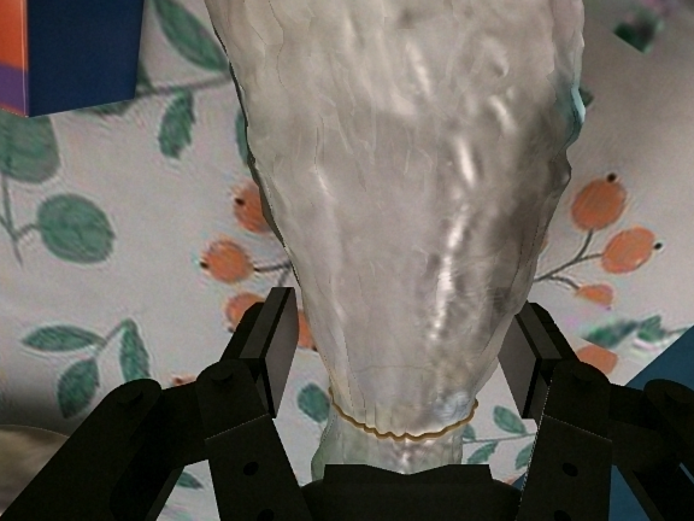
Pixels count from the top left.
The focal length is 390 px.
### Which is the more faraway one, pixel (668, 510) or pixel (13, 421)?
Pixel (13, 421)

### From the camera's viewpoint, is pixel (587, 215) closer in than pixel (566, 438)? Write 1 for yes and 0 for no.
0

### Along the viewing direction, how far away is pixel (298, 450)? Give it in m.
0.224 meters

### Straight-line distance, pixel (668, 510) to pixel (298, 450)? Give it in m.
0.184 meters

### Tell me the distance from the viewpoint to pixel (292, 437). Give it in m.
0.219 meters

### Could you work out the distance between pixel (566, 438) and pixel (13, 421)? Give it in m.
0.276 meters

